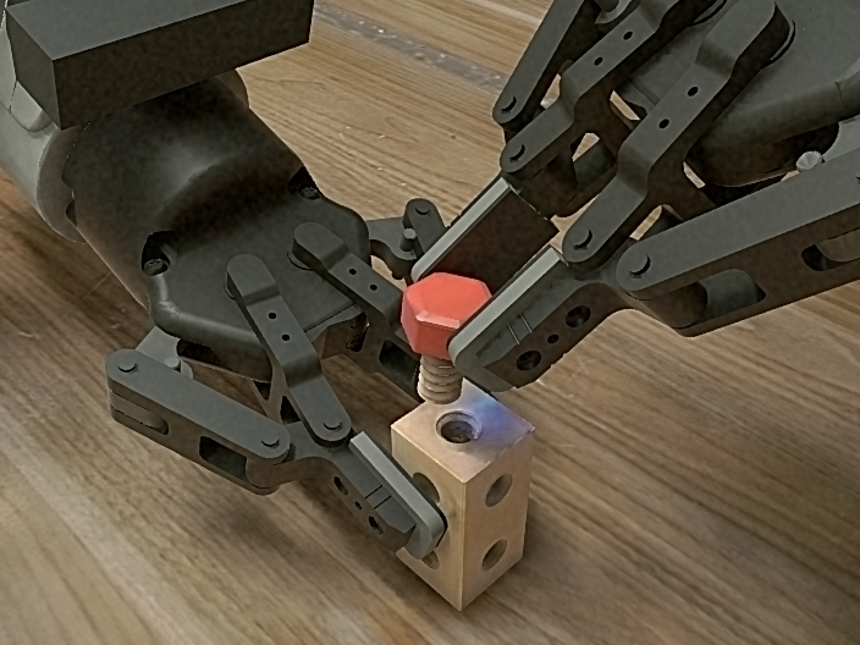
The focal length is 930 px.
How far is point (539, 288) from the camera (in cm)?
21.8
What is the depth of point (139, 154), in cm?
29.5
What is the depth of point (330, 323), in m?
0.299
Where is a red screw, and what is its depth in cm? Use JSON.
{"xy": [431, 314], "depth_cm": 23.0}
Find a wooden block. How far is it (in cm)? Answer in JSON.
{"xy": [490, 492], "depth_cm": 27.4}
